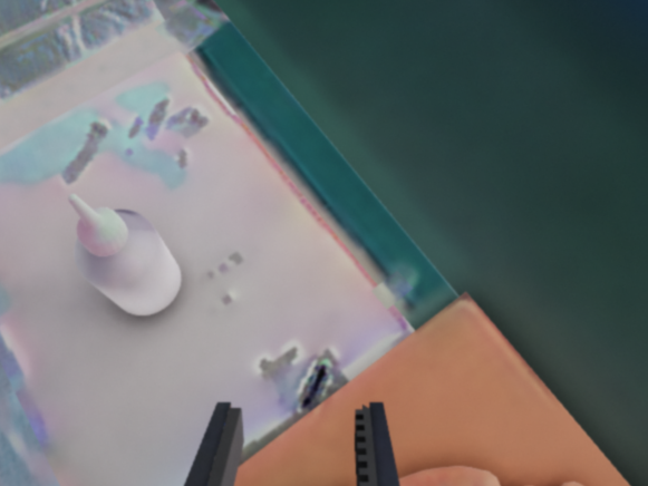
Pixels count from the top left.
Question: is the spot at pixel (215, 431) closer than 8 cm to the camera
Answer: No

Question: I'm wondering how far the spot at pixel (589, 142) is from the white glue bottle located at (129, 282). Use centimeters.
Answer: 26.1 cm

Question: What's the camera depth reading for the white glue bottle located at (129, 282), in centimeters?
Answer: 20.7 cm

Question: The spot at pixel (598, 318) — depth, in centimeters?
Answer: 26.2 cm

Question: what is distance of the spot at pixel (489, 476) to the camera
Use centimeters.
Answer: 20.6 cm

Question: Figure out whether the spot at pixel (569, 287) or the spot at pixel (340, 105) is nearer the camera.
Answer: The spot at pixel (569, 287)

